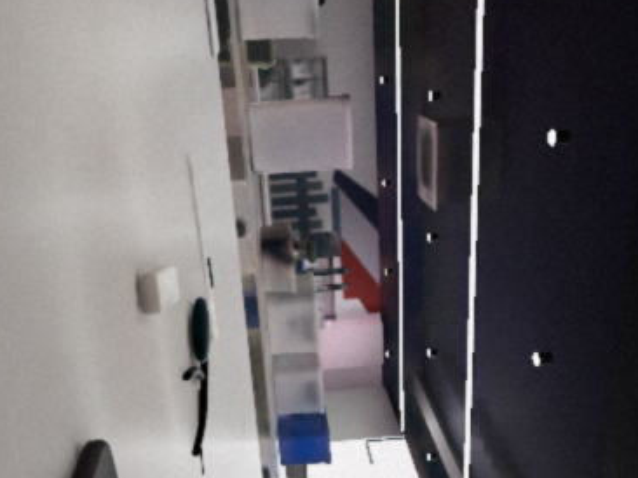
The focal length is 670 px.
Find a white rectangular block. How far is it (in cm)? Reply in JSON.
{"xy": [161, 279], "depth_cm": 41.0}
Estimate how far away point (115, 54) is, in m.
0.393
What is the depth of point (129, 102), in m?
0.422
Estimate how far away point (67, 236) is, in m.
0.275
